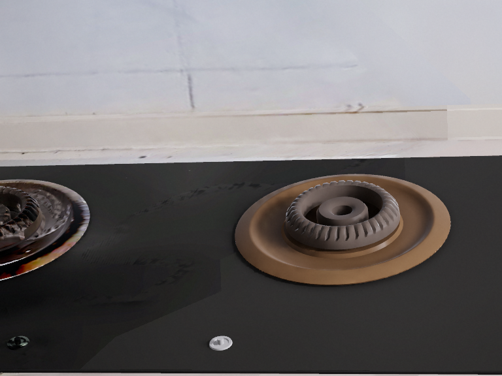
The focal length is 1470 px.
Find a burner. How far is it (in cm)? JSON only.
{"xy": [352, 224], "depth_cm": 151.5}
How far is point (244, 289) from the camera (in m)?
1.46
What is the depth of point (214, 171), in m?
1.68
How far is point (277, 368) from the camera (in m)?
1.34
